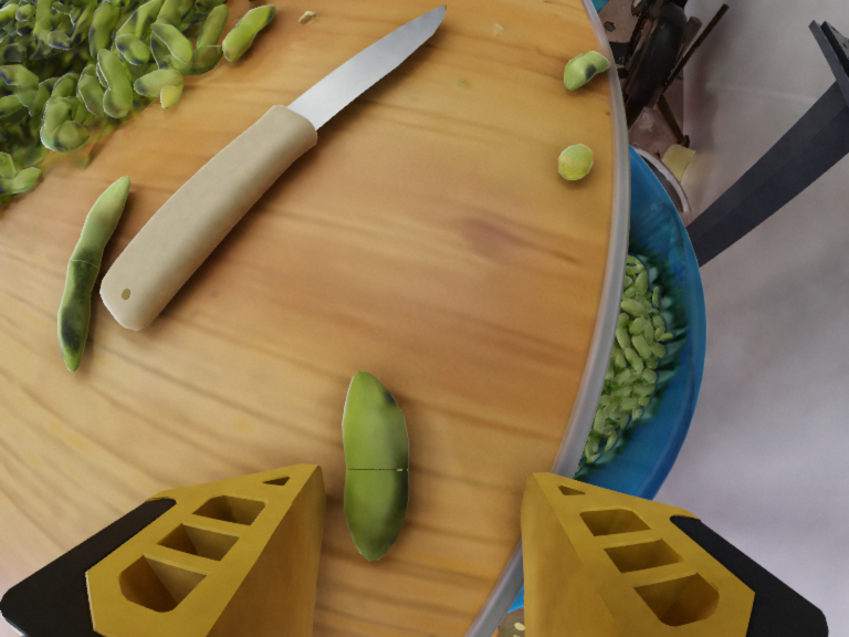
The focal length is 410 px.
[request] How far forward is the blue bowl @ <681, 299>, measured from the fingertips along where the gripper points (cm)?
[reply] Approximately 18.4 cm.
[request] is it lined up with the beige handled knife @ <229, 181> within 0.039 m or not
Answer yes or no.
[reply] No.
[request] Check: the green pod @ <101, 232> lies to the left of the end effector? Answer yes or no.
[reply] Yes.
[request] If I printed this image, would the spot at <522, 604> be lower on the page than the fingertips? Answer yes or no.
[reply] Yes.
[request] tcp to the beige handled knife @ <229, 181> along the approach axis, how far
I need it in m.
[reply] Approximately 0.041 m.
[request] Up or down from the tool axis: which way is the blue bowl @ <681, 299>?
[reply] Down.
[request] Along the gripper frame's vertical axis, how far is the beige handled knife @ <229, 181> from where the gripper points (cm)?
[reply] 6.3 cm up.
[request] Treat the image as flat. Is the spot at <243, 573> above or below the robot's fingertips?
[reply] Below.
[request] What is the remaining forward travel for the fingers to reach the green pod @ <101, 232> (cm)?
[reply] Approximately 3.6 cm.
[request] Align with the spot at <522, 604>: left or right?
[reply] Right.
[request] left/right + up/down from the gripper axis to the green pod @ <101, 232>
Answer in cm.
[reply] 10.4 cm left, 5.4 cm up.
